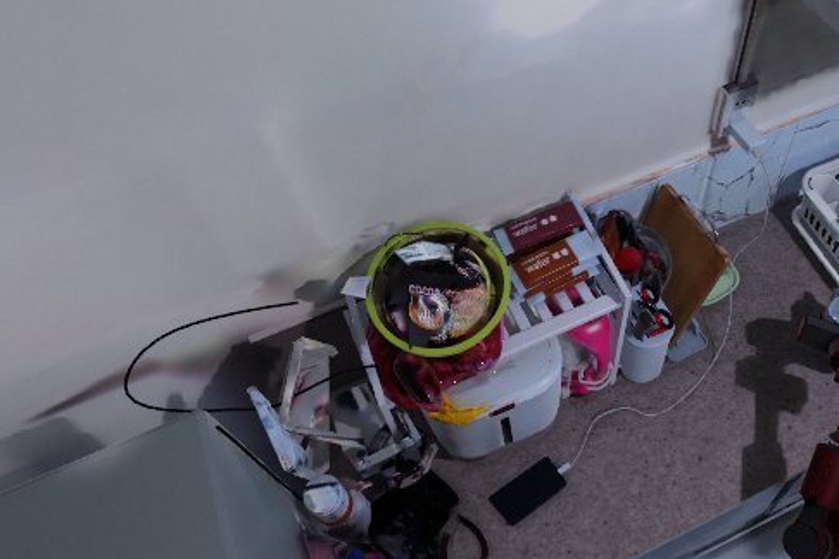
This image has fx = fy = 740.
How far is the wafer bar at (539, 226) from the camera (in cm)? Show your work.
True size ≈ 17.2 cm
Edges: (498, 243), (583, 209)
Size in the image = √((583 - 498)² + (243 - 209)²) = 92 px
Depth = focal length × true size / size in the image = 740 × 17.2 / 92 = 138.3 cm
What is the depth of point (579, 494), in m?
1.485
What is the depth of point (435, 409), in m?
1.235
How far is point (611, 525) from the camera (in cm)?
144.8
